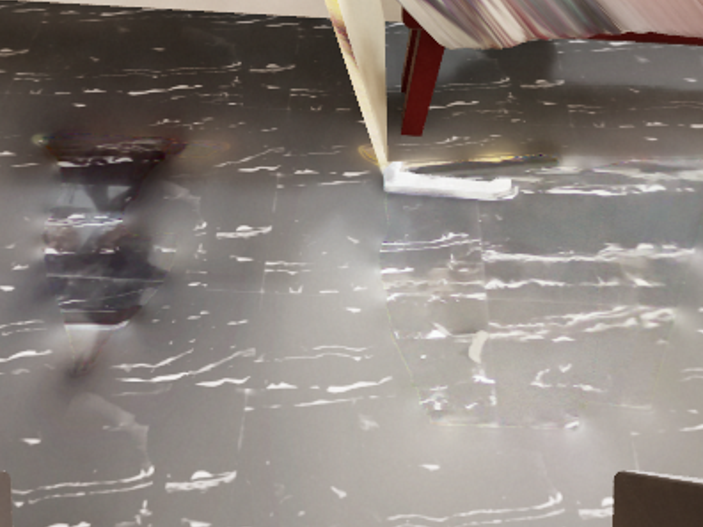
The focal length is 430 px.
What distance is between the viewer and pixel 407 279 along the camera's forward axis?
77.8 cm

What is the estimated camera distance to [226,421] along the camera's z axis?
0.663 meters

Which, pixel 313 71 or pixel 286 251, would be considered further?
pixel 313 71

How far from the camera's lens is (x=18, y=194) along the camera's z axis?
32.56 inches

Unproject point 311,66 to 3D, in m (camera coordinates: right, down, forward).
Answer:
(-0.094, -0.451, 0.997)

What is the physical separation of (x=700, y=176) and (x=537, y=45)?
0.465 meters

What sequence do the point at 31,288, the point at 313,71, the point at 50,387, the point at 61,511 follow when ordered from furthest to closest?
the point at 313,71 > the point at 31,288 > the point at 50,387 > the point at 61,511

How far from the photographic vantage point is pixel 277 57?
3.300 ft

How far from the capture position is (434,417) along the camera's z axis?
0.677m

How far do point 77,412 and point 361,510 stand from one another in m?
0.469

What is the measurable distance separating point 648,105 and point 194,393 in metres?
1.117

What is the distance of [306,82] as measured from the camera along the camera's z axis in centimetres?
97.6

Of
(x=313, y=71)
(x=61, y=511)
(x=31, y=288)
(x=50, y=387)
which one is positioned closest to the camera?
(x=61, y=511)

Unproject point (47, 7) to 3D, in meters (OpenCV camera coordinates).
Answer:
(-0.746, -0.622, 1.053)

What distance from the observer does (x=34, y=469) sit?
2.048 ft

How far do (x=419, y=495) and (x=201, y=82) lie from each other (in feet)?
3.066

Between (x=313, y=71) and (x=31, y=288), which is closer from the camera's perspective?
(x=31, y=288)

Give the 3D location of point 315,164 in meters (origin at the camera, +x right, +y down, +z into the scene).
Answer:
(-0.076, -0.202, 0.881)

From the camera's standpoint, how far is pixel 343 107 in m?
0.948

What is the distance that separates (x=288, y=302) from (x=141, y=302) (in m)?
0.259

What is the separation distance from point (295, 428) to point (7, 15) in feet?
3.924

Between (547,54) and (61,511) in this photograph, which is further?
(547,54)

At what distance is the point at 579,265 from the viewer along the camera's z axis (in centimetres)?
80.3
